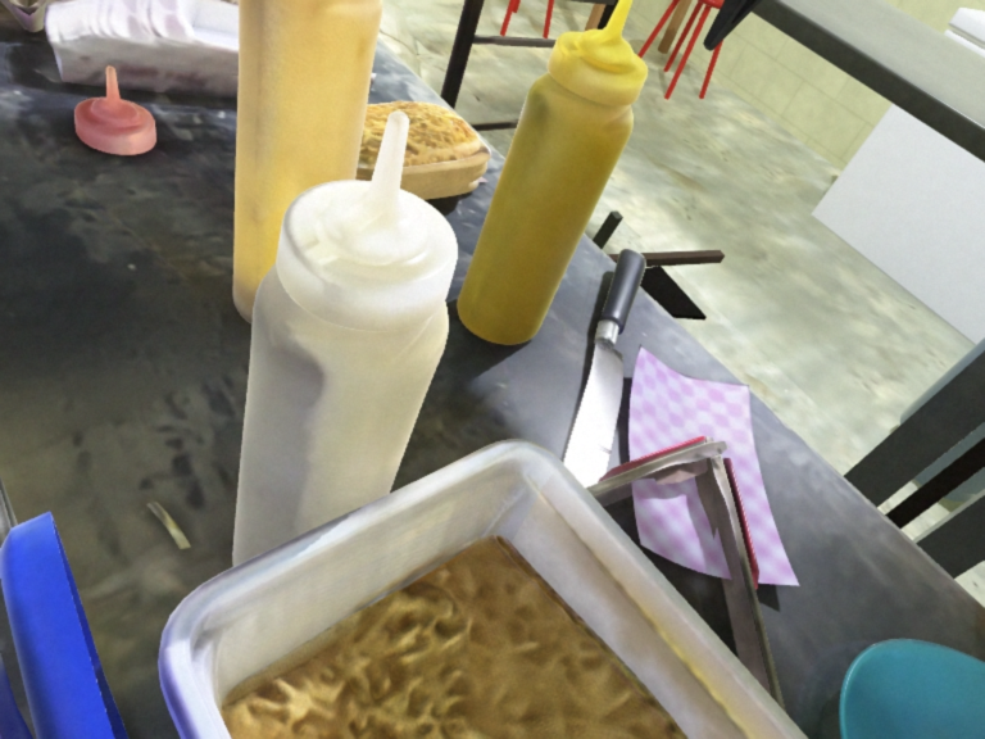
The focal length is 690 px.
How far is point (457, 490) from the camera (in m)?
0.293
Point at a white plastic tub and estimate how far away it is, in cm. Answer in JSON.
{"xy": [623, 599], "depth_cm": 28.6}
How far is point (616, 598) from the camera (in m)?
0.289
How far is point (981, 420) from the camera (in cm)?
64.2
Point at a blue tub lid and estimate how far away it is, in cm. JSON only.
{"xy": [37, 574], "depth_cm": 13.3}
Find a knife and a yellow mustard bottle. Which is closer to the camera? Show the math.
Knife: at (600, 420), depth ~ 46.6 cm
Yellow mustard bottle: at (539, 159), depth ~ 39.6 cm
Depths: 39.6 < 46.6
Answer: yellow mustard bottle
